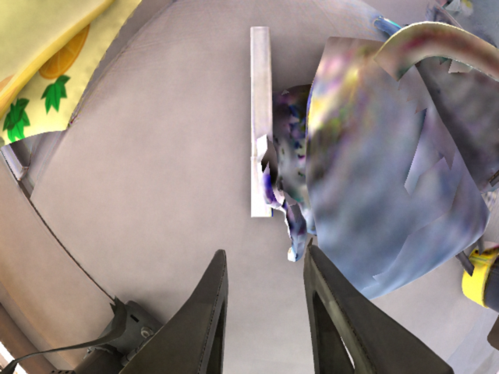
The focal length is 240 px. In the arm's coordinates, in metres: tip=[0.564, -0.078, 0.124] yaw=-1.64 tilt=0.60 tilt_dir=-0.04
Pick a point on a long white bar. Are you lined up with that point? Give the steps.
Long white bar: at (263, 94)
Spot straight below the gripper: (260, 222)
Error right in the image ~ 0.002 m
Error up in the image ~ 0.102 m
Image right, in the arm's axes = (cos(yaw), sin(yaw)) = (cos(-1.64), sin(-1.64)) = (-0.069, -0.998)
Image up, in the arm's axes = (-sin(yaw), cos(yaw)) = (0.998, -0.069)
Move = error right * image right + error up * image up = 0.002 * (-0.069, -0.998) + 0.102 * (0.998, -0.069) = (0.102, -0.009) m
Target = tip + move = (0.564, -0.078) + (0.102, -0.009) = (0.666, -0.087) m
Distance to move = sqrt(0.102**2 + (-0.009)**2) = 0.102 m
Lined up (within 0.02 m)? 0.102 >= 0.02, so no
